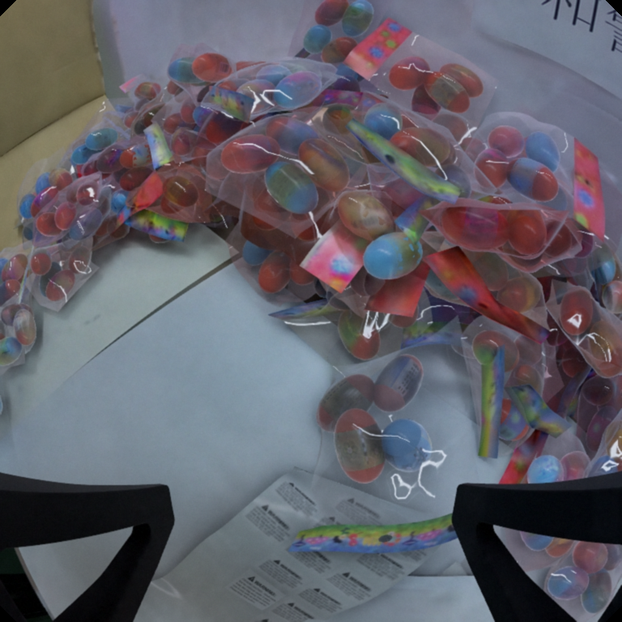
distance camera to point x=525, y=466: 160 mm.
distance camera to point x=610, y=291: 150 mm.
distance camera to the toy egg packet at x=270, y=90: 172 mm.
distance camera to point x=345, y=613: 109 mm.
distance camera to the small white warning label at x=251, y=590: 117 mm.
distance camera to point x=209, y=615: 106 mm.
